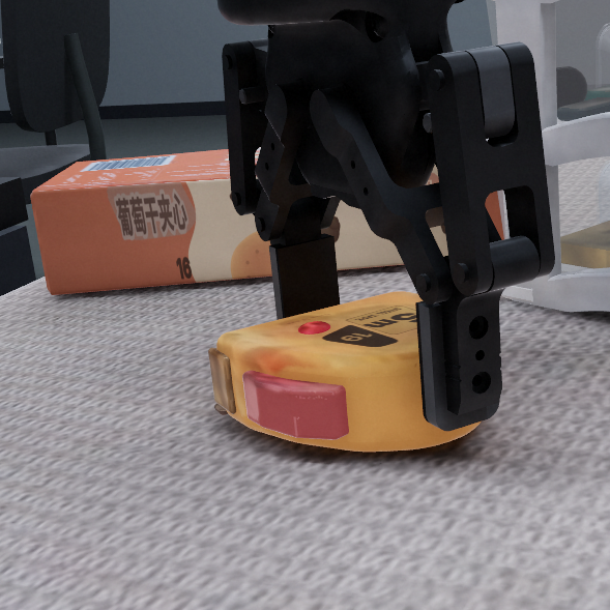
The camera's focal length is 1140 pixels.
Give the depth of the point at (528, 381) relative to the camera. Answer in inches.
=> Around 15.3 inches
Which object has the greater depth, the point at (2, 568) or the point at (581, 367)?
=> The point at (581, 367)
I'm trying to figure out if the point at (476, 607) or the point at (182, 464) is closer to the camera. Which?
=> The point at (476, 607)
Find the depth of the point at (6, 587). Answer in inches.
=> Around 11.4 inches
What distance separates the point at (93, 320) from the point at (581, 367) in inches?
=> Around 8.7 inches
